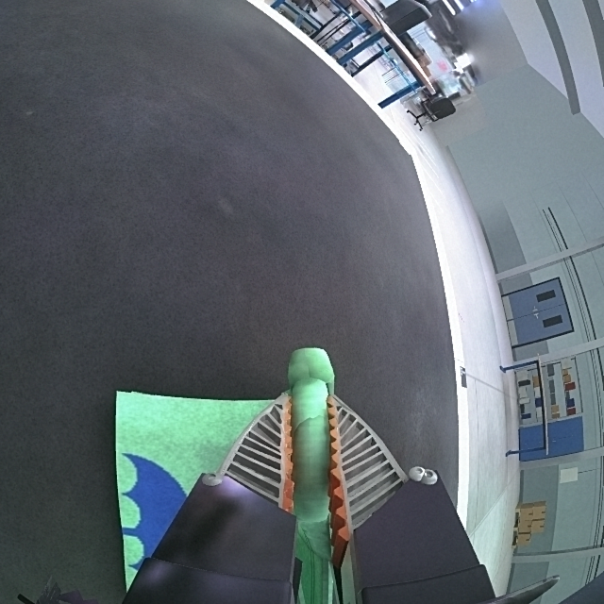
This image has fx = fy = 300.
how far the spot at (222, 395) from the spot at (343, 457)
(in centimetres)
13.4 cm
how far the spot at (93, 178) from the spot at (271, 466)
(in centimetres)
19.7 cm
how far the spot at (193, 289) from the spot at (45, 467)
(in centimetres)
14.4 cm
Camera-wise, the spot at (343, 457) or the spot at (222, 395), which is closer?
the spot at (343, 457)
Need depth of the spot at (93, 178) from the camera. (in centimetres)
15.1 cm
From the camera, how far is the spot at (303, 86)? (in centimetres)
41.1 cm
